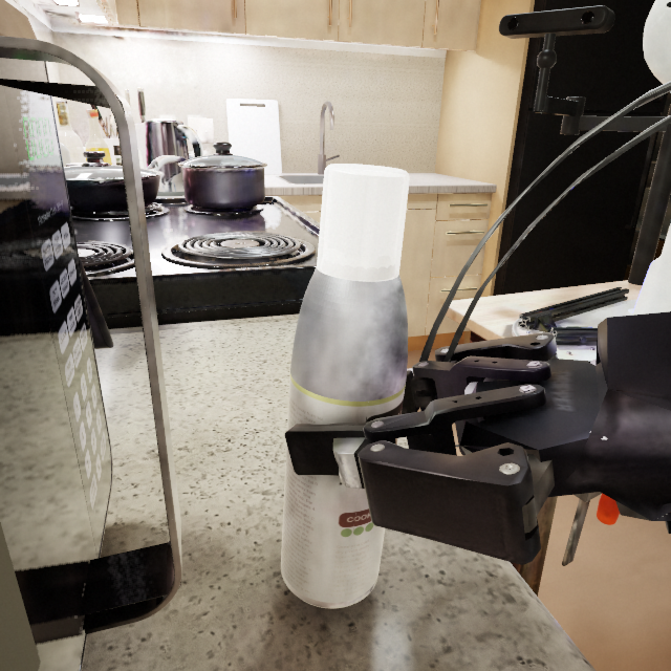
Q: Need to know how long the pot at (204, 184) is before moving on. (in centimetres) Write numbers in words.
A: eighteen centimetres
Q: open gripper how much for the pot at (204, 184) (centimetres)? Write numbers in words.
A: eight centimetres
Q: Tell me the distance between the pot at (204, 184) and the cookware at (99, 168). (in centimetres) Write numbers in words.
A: twenty-one centimetres
